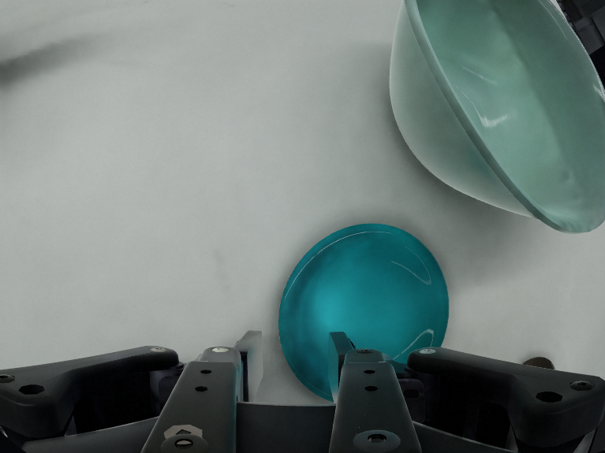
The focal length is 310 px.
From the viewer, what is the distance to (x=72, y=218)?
5.33 inches

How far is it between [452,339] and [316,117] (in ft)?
0.527

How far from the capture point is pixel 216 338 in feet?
0.484

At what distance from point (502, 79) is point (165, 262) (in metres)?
0.252

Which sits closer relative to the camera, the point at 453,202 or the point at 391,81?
the point at 391,81

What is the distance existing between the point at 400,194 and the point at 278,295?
9.0 centimetres

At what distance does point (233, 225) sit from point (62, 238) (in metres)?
0.095

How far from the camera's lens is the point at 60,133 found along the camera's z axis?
0.136m

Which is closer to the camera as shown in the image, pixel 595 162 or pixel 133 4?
pixel 595 162

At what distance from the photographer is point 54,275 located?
0.427ft

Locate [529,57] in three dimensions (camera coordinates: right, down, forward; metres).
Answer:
(0.160, -0.119, 0.158)

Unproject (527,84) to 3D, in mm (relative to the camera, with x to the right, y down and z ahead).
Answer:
(162, -102, 170)

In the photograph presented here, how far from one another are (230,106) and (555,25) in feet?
0.725

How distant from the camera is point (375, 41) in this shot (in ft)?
0.612

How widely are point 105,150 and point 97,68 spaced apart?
56 mm

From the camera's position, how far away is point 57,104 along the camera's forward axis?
0.137m

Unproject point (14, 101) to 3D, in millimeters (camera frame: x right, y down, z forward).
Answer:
(-183, -80, 129)

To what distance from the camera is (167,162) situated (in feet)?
0.492

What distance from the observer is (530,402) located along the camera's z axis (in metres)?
0.040

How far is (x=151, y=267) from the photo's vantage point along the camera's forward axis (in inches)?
5.66
